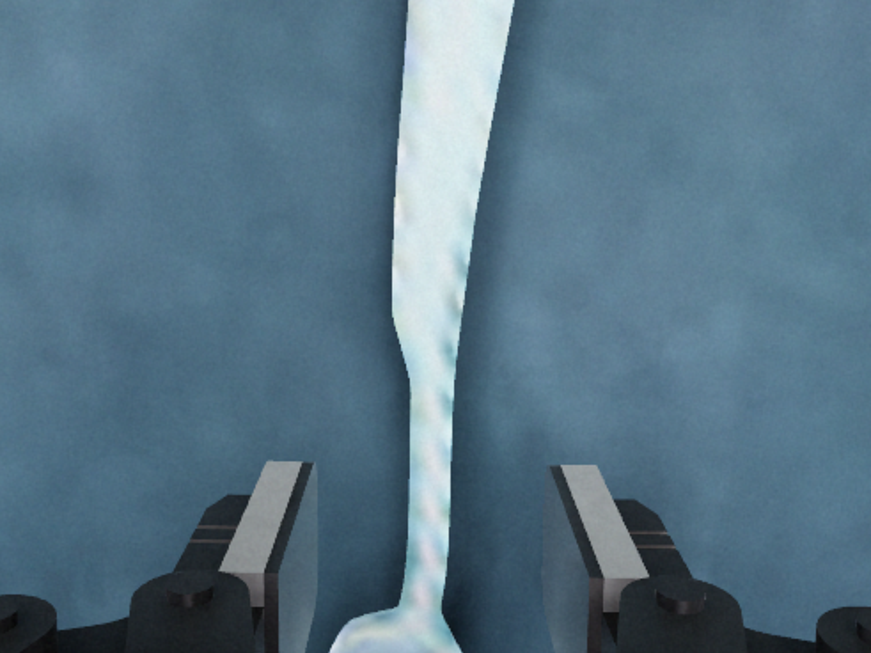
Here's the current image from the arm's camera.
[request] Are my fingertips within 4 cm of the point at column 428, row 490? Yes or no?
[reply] Yes.
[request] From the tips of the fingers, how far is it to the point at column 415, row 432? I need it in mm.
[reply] Around 28 mm.
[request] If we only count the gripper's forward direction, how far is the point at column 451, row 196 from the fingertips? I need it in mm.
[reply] Around 29 mm.
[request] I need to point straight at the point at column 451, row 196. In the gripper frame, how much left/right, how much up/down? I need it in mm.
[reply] 3 mm to the right / 45 mm up.
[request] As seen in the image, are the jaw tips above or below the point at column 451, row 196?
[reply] Below.
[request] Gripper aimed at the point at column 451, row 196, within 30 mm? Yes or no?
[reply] No.
